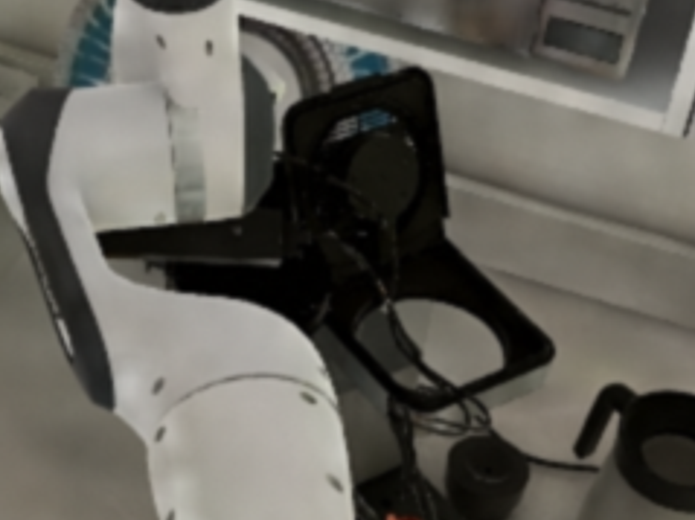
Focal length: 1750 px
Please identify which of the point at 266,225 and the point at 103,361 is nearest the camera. the point at 103,361
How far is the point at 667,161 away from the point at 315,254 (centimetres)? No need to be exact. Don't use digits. sixty-six centimetres
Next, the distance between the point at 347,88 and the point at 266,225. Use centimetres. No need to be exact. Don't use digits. thirty-one centimetres
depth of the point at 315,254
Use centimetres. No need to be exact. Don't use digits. one hundred forty-nine centimetres
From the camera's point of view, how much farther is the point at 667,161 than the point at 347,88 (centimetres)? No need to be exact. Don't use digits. forty-eight centimetres
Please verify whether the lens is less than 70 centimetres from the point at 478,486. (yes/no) no
